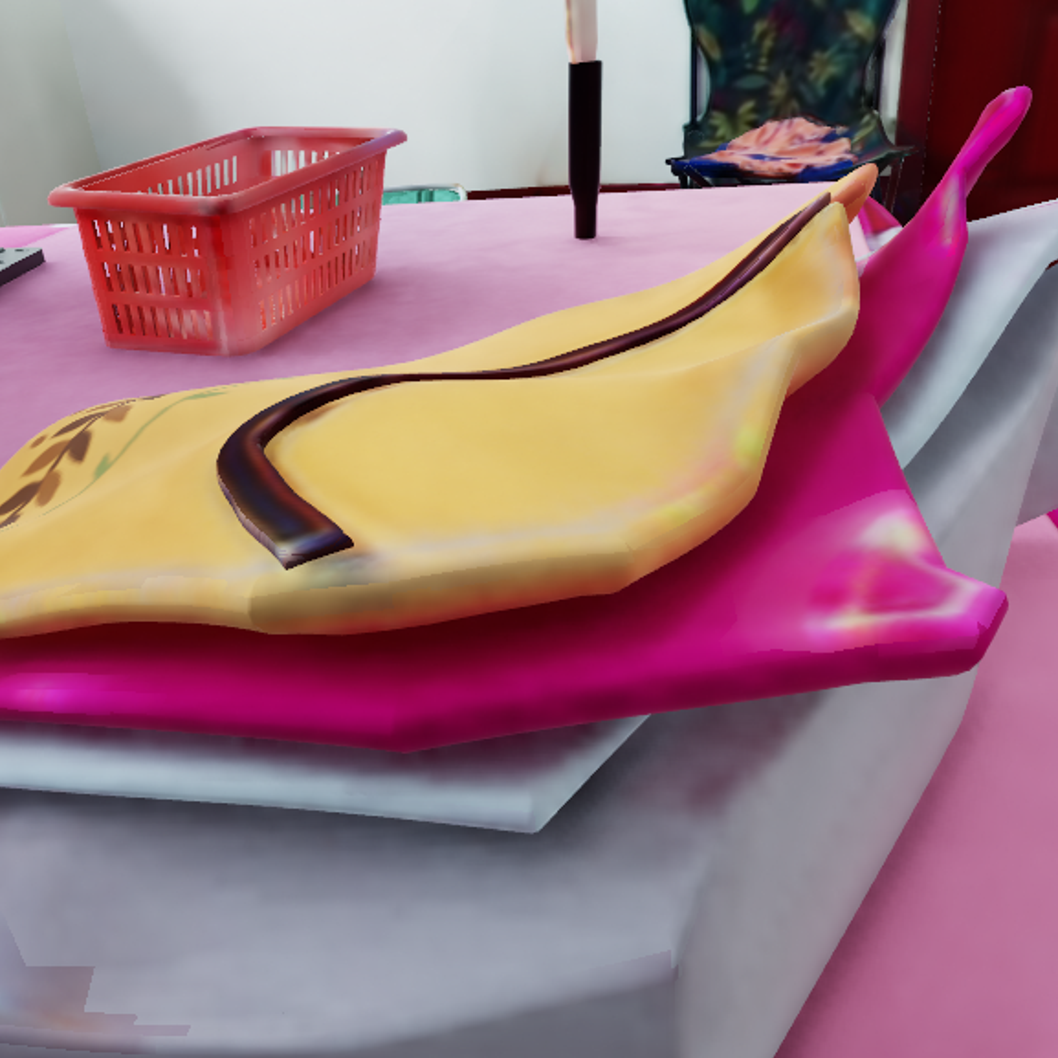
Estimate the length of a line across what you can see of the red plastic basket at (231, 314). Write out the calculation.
Real size ≈ 18.9 cm
Edge pixels: (92, 289), (381, 198)
Apparent size = √((381 - 92)² + (289 - 198)²) = 303 px
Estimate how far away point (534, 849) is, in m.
0.155
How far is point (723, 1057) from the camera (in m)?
0.168
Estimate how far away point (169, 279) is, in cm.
57.4
